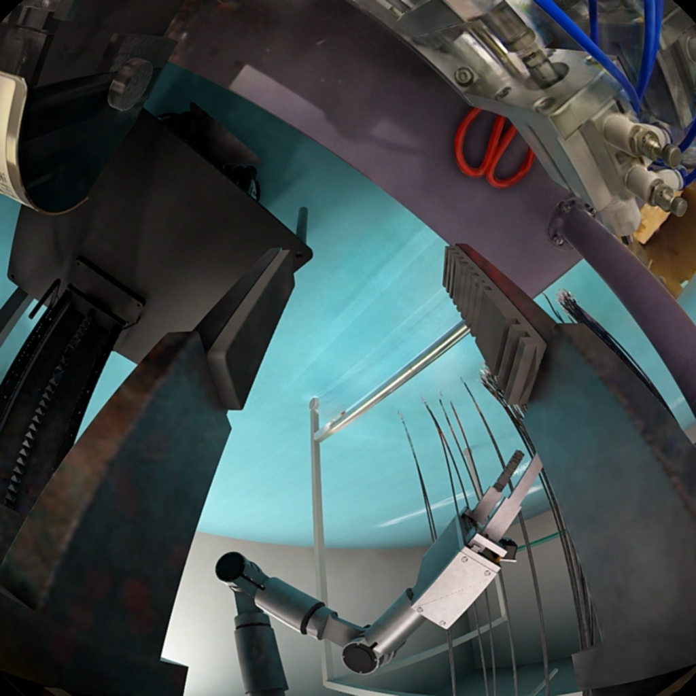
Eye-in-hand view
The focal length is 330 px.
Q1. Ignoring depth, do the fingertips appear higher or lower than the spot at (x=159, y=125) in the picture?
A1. Lower.

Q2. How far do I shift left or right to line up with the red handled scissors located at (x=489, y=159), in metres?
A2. Right 0.102 metres.

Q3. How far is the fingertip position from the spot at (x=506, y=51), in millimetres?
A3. 156 millimetres.

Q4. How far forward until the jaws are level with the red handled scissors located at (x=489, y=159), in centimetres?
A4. 17.6 centimetres.

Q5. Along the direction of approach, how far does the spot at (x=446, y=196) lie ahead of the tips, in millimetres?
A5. 190 millimetres.

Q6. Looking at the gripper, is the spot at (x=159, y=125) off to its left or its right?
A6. Left.

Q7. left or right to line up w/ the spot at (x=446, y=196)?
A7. Right.

